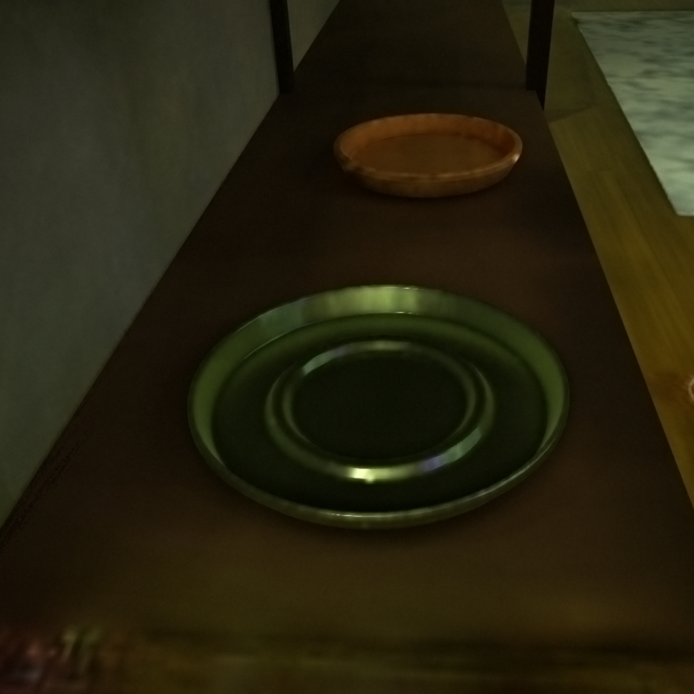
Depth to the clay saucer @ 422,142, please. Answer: About 0.751 m.
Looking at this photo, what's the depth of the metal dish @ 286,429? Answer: About 0.387 m.
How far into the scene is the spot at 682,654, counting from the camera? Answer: About 0.274 m.
